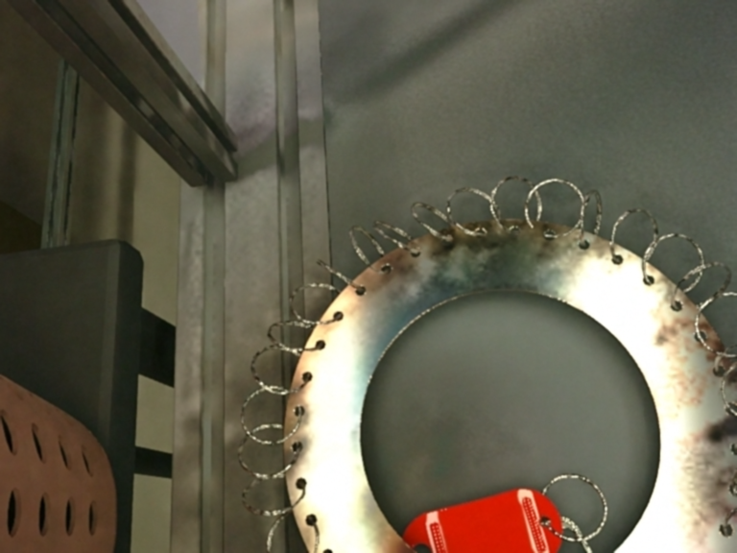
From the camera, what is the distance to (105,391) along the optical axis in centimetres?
26.1

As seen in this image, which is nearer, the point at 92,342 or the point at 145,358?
the point at 92,342

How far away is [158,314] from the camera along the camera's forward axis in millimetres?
1311

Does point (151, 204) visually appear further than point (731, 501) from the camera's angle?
Yes

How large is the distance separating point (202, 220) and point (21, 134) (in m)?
1.42

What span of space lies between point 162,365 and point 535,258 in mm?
187

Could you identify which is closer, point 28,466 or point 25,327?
point 28,466

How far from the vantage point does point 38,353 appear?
27.1 centimetres

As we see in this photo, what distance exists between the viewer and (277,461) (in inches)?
9.56

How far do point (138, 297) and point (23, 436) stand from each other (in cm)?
10.2

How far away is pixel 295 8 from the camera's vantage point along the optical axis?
303mm

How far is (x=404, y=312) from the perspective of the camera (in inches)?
9.31

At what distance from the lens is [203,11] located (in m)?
0.31

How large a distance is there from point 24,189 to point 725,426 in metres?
1.50

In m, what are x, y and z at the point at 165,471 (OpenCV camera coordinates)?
(-0.224, 0.216, 0.803)

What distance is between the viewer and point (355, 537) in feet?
0.71

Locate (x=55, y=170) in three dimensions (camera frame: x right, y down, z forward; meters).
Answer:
(-0.500, -0.169, 1.161)
